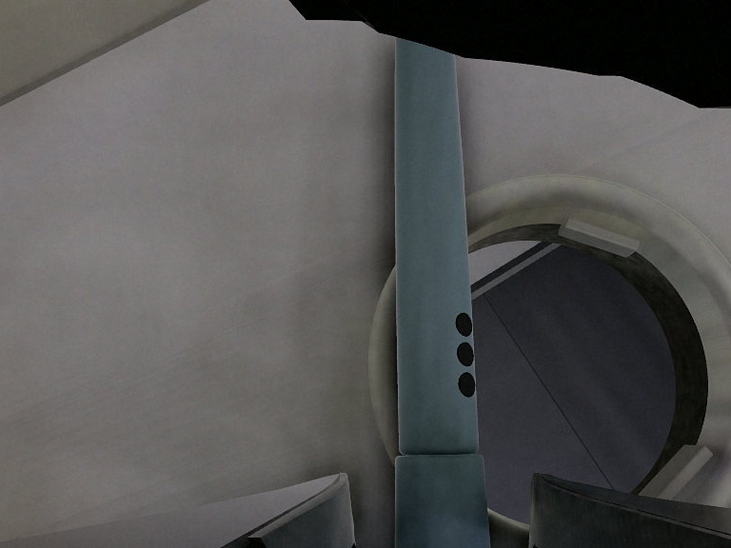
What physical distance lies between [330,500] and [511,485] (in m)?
0.81

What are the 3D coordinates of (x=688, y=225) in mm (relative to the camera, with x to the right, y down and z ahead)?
(58, -9, 113)

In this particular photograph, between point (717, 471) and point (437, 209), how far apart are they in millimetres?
63

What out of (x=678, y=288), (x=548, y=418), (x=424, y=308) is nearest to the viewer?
(x=424, y=308)

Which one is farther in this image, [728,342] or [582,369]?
[582,369]

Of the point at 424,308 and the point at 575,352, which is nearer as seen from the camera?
the point at 424,308

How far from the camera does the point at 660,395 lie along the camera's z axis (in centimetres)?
83.7

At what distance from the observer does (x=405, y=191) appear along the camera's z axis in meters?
0.10

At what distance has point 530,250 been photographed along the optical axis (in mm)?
806

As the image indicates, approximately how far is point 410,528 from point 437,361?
24 millimetres

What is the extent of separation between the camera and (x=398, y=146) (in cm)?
10.9

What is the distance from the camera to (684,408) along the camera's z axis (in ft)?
0.42

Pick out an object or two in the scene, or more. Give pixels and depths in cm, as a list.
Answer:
- blue pen (433,396): 9.4 cm
- beige cable hole grommet (699,469): 10.5 cm

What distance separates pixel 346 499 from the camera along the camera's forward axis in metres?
0.09

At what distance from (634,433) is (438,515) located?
83.2 centimetres

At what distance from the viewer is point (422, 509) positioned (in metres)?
0.09

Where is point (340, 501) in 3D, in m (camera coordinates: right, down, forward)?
(-0.003, 0.028, 0.079)

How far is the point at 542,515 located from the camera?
8.7cm
